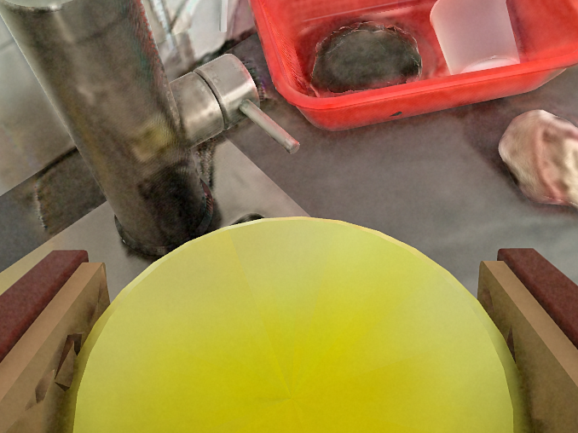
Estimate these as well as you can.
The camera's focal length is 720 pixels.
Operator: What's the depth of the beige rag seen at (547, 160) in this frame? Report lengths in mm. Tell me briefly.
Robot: Around 430 mm.
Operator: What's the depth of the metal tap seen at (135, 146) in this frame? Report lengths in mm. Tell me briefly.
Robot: Around 350 mm.
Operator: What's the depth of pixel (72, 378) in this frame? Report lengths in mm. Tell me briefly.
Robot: Around 55 mm.
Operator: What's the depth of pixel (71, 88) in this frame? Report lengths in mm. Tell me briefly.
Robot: Around 306 mm.
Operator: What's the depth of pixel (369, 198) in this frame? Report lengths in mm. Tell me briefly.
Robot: Around 463 mm.
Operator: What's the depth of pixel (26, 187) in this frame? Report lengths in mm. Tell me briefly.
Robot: Around 489 mm.
